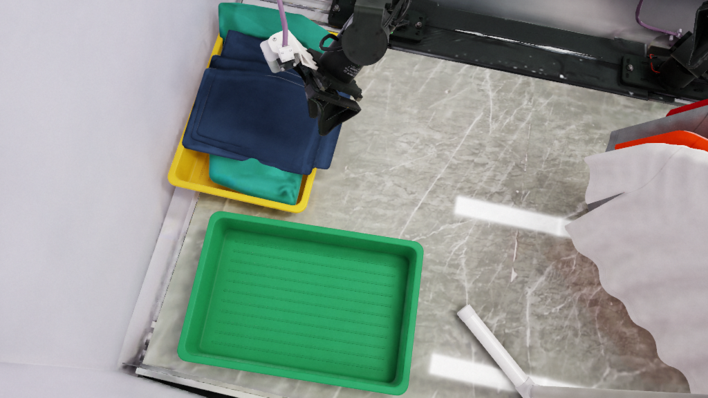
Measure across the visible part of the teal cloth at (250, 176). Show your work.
True span ≈ 17.0 cm
Edges: (208, 167), (299, 188)
Span in pixels = sqrt((299 - 208)^2 + (188 - 167)^2) = 93 px
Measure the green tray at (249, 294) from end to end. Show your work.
True span ≈ 37.4 cm
Edges: (192, 284), (416, 320)
Span in pixels = sqrt((416 - 192)^2 + (320 - 284)^2) = 227 px
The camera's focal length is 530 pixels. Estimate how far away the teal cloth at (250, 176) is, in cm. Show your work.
Depth = focal length * true span / span in pixels = 530 * 17.0 / 93 = 96.9 cm
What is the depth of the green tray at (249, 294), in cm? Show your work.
Depth = focal length * true span / span in pixels = 530 * 37.4 / 227 = 87.3 cm
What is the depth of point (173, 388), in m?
0.923
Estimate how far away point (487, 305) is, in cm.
94.9
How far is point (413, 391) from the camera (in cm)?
90.1
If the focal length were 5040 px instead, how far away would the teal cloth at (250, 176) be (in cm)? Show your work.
Depth = focal length * true span / span in pixels = 5040 * 17.0 / 93 = 921.3 cm
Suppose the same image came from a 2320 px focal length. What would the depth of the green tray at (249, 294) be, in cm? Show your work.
Depth = focal length * true span / span in pixels = 2320 * 37.4 / 227 = 382.2 cm
